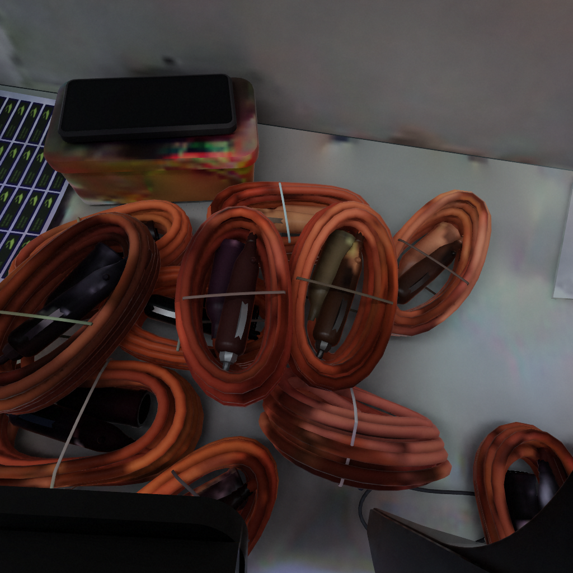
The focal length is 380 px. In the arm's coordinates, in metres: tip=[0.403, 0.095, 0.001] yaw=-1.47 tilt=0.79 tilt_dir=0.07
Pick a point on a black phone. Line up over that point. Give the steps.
Black phone: at (161, 98)
Where the gripper would land: (267, 498)
Error right in the image ≈ -0.114 m
Error up in the image ≈ 0.305 m
Image right, in the arm's axes = (cos(yaw), sin(yaw)) = (cos(-1.47), sin(-1.47)) = (0.101, -0.995)
Image up, in the arm's axes = (-sin(yaw), cos(yaw)) = (0.995, 0.101)
Move = error right * image right + error up * image up = -0.114 * (0.101, -0.995) + 0.305 * (0.995, 0.101) = (0.292, 0.144) m
New position = tip + move = (0.403, 0.095) + (0.292, 0.144) = (0.695, 0.239) m
Length of the move = sqrt(0.292^2 + 0.144^2) = 0.326 m
Lined up already (within 0.02 m)? 0.326 >= 0.02, so no
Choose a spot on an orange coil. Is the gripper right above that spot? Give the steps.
Orange coil: at (229, 306)
Where the gripper would land: (267, 498)
Error right in the image ≈ -0.033 m
Error up in the image ≈ 0.111 m
Image right, in the arm's axes = (cos(yaw), sin(yaw)) = (cos(-1.47), sin(-1.47)) = (0.101, -0.995)
Image up, in the arm's axes = (-sin(yaw), cos(yaw)) = (0.995, 0.101)
Move = error right * image right + error up * image up = -0.033 * (0.101, -0.995) + 0.111 * (0.995, 0.101) = (0.107, 0.044) m
New position = tip + move = (0.403, 0.095) + (0.107, 0.044) = (0.510, 0.139) m
Length of the move = sqrt(0.107^2 + 0.044^2) = 0.116 m
Lined up (within 0.02 m)? 0.116 >= 0.02, so no
